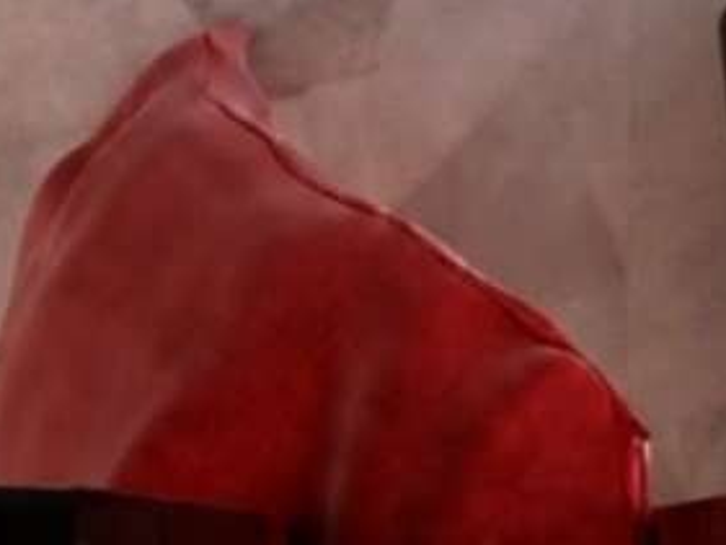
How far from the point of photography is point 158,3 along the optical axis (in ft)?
2.206

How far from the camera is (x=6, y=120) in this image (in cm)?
68.9

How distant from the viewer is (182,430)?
0.695 feet

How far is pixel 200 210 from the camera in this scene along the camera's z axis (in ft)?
1.005

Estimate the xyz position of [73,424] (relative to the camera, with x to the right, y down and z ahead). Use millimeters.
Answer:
(-58, 30, 291)

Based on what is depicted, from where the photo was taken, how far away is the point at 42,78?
0.683 meters

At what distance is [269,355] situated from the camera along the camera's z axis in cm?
21.3

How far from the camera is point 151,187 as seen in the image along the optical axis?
35.3 cm

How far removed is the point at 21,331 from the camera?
0.381m

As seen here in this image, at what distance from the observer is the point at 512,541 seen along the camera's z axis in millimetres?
148

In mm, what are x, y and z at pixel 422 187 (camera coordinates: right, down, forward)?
(30, -43, 696)

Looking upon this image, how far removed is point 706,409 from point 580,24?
0.217 metres

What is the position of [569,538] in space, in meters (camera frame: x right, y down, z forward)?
(0.022, 0.028, 0.147)

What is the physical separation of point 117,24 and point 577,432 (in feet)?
1.847
